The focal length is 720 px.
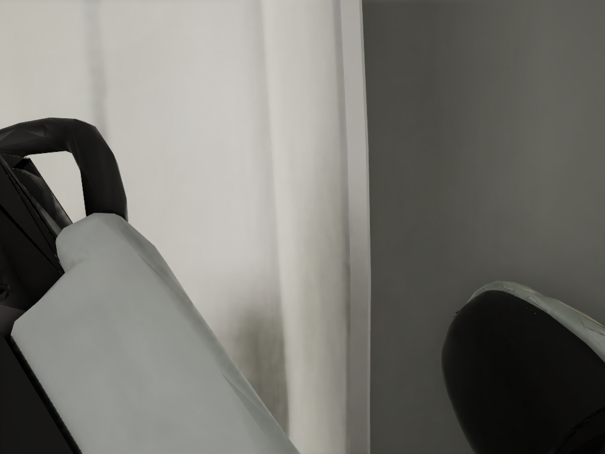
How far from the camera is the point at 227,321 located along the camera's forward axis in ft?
0.626

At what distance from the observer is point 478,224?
0.189 m

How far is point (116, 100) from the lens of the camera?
0.184 m

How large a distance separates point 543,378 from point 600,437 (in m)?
0.012

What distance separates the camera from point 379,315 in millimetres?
192

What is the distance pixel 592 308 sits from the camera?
0.627 feet

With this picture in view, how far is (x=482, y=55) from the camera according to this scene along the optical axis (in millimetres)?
183

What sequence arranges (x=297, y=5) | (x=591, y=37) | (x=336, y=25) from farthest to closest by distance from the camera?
(x=591, y=37), (x=297, y=5), (x=336, y=25)

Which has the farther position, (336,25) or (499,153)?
(499,153)

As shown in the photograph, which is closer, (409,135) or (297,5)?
(297,5)

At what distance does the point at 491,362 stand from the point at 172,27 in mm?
117

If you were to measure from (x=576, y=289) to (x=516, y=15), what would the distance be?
73mm

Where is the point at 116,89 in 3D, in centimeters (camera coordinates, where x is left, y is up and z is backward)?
(4.7, 3.5, -18.4)

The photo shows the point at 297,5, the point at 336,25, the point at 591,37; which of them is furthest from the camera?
the point at 591,37

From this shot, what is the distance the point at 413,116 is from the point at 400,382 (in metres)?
0.071

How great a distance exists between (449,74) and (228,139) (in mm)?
59

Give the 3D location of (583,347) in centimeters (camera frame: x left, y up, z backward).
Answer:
(-4.3, -1.8, -11.0)

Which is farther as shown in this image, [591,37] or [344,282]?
[591,37]

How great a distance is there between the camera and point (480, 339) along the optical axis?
0.118 meters

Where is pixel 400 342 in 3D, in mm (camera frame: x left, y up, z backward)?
(-26, -31, -193)

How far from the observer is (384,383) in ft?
0.638

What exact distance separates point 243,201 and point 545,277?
8.2cm

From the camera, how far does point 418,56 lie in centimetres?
18.4
